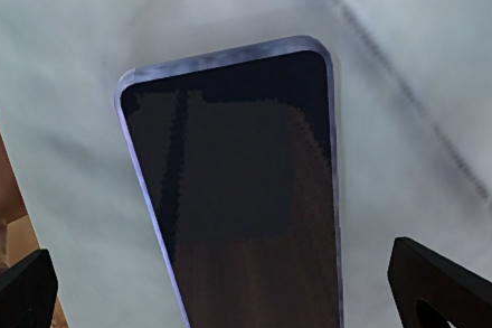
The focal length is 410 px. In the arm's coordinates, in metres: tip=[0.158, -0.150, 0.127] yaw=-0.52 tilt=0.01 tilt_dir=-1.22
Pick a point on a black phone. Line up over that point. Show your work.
Black phone: at (239, 184)
Going straight down, the gripper lands at: (212, 157)
Gap right in the image ≈ 0.010 m
Gap up in the image ≈ -0.013 m
Image right, in the arm's axes = (cos(yaw), sin(yaw)) = (cos(-0.52), sin(-0.52)) = (0.868, -0.497)
Image up, in the arm's axes = (-sin(yaw), cos(yaw)) = (0.497, 0.868)
Move = gap right · image right + gap up · image up = 0.010 · (0.868, -0.497) + (-0.013) · (0.497, 0.868) = (0.002, -0.016) m
Goal = tip + move = (0.158, -0.150) + (0.002, -0.016) = (0.160, -0.166) m
Length of the move = √(0.002² + (-0.016)²) = 0.016 m
Already lined up (within 0.02 m)? 0.016 < 0.02, so yes
